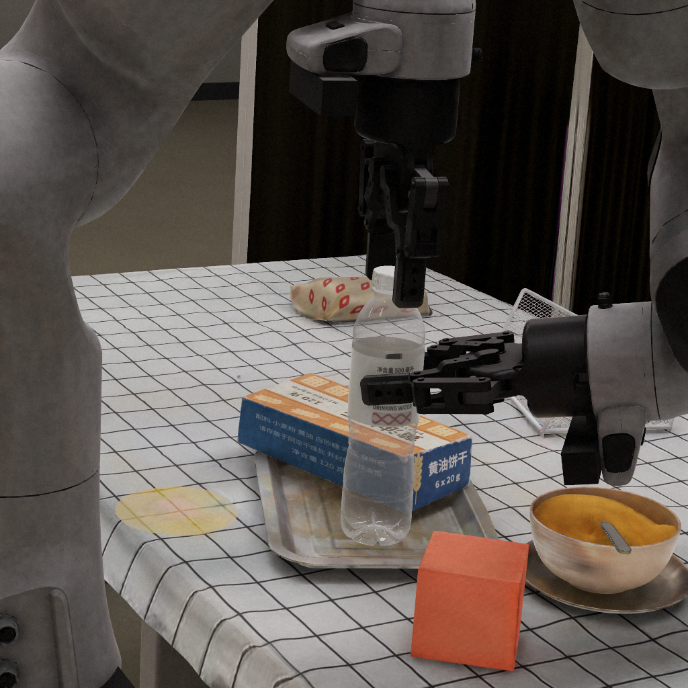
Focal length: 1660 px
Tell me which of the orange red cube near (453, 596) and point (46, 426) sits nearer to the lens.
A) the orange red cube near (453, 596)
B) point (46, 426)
B)
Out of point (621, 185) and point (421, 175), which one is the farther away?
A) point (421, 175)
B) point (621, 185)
B)
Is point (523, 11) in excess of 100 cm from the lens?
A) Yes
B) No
A)
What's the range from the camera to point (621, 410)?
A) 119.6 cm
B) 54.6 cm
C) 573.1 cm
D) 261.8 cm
A)
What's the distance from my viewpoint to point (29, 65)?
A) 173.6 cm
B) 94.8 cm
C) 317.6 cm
B)
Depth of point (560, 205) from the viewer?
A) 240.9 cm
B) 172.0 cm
A)
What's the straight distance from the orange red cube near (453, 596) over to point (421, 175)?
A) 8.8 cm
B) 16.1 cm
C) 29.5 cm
C)
